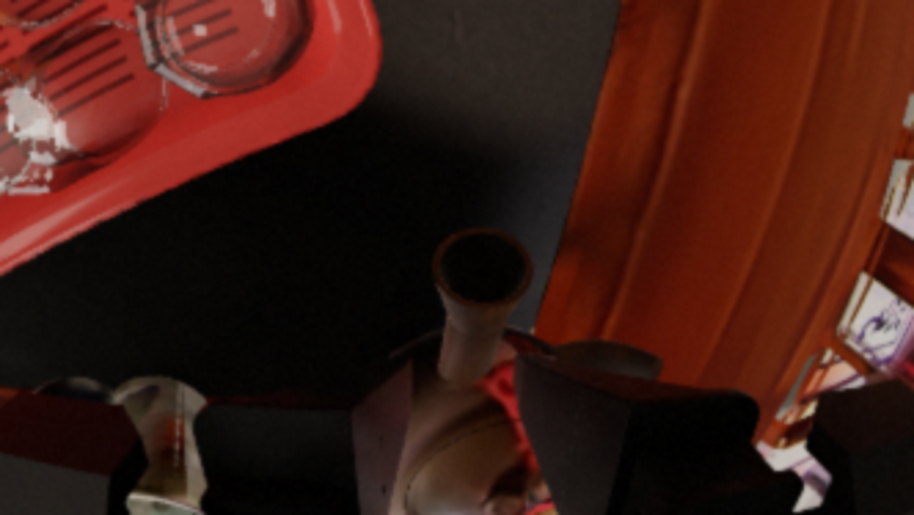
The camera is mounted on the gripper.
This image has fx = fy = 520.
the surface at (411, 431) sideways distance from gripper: left: 0.017 m
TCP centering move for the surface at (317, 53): left: 0.041 m / up: 0.091 m
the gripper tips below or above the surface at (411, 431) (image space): above
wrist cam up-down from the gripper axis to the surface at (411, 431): down: 0.047 m
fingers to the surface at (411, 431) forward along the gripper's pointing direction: 0.033 m
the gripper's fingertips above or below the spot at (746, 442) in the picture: above
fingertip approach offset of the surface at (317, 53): 0.007 m
